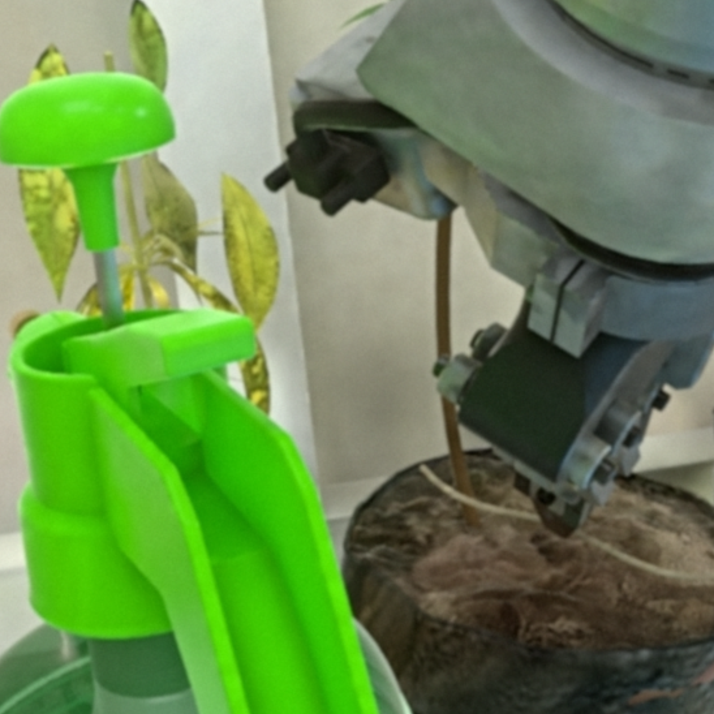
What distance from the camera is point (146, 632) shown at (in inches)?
9.02

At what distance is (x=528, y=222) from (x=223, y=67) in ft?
1.00

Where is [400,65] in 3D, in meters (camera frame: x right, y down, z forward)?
(0.007, -0.050, 0.231)

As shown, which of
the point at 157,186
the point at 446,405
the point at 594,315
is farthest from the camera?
the point at 446,405

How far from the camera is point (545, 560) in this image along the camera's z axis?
0.42 meters

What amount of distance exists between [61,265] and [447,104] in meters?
0.18

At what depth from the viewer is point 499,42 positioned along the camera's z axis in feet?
0.67

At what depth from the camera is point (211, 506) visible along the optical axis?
22.0 centimetres

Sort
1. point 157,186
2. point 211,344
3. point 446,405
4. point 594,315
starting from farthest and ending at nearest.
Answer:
point 446,405 → point 157,186 → point 594,315 → point 211,344

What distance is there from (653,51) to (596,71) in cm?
1.2

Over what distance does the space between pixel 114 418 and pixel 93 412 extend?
12mm

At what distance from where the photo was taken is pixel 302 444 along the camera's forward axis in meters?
0.58

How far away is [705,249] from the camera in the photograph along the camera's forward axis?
8.79 inches

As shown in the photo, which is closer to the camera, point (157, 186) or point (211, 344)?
point (211, 344)

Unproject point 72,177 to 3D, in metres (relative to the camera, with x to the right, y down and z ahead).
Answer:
(-0.046, -0.029, 0.222)

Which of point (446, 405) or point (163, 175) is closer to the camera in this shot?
point (163, 175)

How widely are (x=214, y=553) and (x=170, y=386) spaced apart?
1.29 inches

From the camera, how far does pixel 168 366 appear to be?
0.18m

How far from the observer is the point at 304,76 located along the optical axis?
0.960 feet

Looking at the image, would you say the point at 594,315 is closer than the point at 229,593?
No

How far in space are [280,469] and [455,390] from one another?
91mm

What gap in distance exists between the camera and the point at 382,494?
0.47m

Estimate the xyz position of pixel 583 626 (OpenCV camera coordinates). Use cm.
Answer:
(6.3, 7.4, 38.4)
